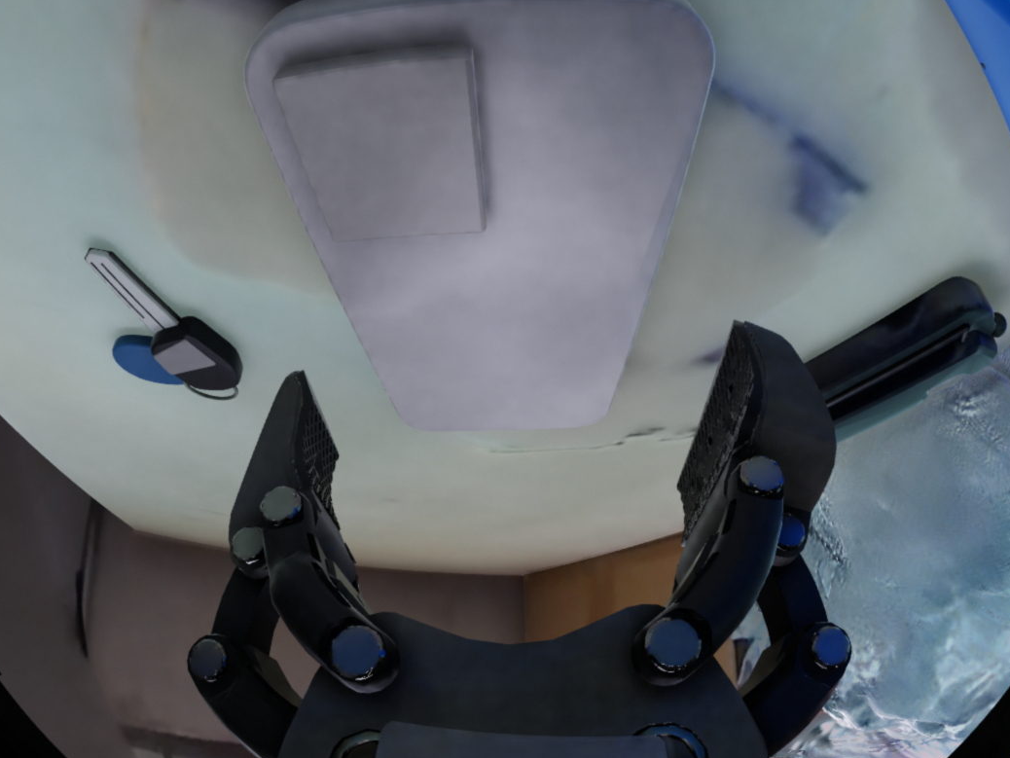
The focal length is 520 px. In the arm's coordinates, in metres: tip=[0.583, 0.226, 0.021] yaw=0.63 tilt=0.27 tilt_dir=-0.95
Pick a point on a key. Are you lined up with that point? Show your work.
Key: pixel (205, 363)
Going straight down, the gripper lands at: (511, 322)
Offset right in the image ≈ -0.104 m
Offset up in the image ≈ -0.016 m
Image right, in the arm's axes = (cos(yaw), sin(yaw)) = (cos(0.63), sin(0.63)) = (0.808, 0.589)
Image up, in the arm's axes = (-sin(yaw), cos(yaw)) = (-0.589, 0.808)
Move = offset right × image right + offset up × image up = -0.104 × (0.808, 0.589) + (-0.016) × (-0.589, 0.808) = (-0.075, -0.074) m
Target = tip + move = (0.583, 0.226) + (-0.075, -0.074) = (0.508, 0.152) m
Length of the move = √((-0.075)² + (-0.074)²) = 0.105 m
Lined up (within 0.02 m)? 0.105 ≥ 0.02, so no
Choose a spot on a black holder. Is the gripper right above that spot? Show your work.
Black holder: pixel (908, 352)
Going straight down, the gripper lands at: (511, 322)
Offset right in the image ≈ 0.142 m
Offset up in the image ≈ -0.018 m
Image right, in the arm's axes = (cos(yaw), sin(yaw)) = (cos(0.63), sin(0.63)) = (0.808, 0.589)
Image up, in the arm's axes = (-sin(yaw), cos(yaw)) = (-0.589, 0.808)
Move = offset right × image right + offset up × image up = 0.142 × (0.808, 0.589) + (-0.018) × (-0.589, 0.808) = (0.125, 0.069) m
Target = tip + move = (0.583, 0.226) + (0.125, 0.069) = (0.708, 0.295) m
Length of the move = √(0.125² + 0.069²) = 0.143 m
Lined up (within 0.02 m)? 0.143 ≥ 0.02, so no
